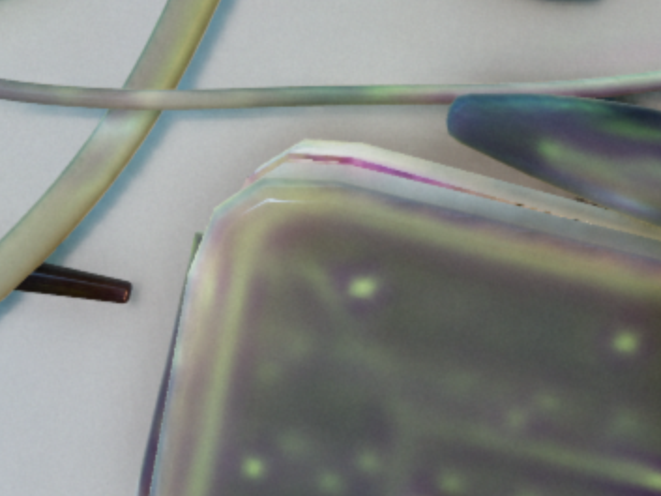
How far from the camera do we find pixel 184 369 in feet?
0.503

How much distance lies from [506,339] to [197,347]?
0.101ft

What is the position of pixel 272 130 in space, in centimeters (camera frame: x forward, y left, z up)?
(17.8, 0.7, 1.4)

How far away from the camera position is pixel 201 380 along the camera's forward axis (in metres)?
0.153

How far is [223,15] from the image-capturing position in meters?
0.176

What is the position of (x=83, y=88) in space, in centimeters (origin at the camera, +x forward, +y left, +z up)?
(17.1, 2.7, 1.8)

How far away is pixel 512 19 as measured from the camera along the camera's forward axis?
173 millimetres

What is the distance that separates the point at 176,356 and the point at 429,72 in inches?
1.82

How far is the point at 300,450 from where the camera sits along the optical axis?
154 mm

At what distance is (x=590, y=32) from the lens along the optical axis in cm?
17.2

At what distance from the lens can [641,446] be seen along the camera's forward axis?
14.9 cm

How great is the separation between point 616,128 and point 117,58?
59mm

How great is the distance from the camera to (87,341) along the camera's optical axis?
0.184 m

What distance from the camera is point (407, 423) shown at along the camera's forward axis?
152 mm

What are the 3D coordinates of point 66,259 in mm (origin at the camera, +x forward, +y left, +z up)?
(183, 31, -1)
